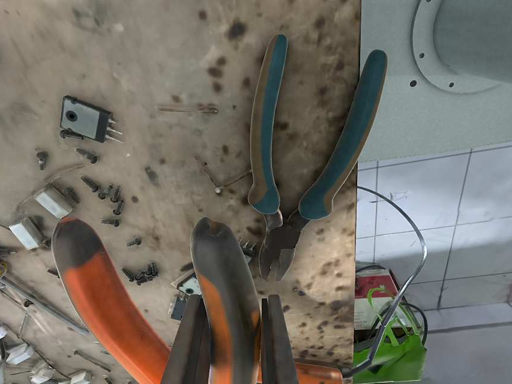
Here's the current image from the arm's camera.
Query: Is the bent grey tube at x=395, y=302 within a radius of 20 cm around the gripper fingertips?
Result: No
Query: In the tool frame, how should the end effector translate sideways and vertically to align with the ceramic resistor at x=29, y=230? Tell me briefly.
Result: Shift 15.6 cm to the left and 1.7 cm down.
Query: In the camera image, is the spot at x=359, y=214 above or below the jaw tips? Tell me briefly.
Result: The spot at x=359, y=214 appears above the jaw tips in the camera image.
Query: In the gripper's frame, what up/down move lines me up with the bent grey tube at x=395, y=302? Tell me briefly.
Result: You'd move 16.7 cm down.
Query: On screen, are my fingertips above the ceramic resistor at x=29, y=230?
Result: No.
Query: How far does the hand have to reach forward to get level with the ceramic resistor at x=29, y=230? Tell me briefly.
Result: Close to 10.6 cm.
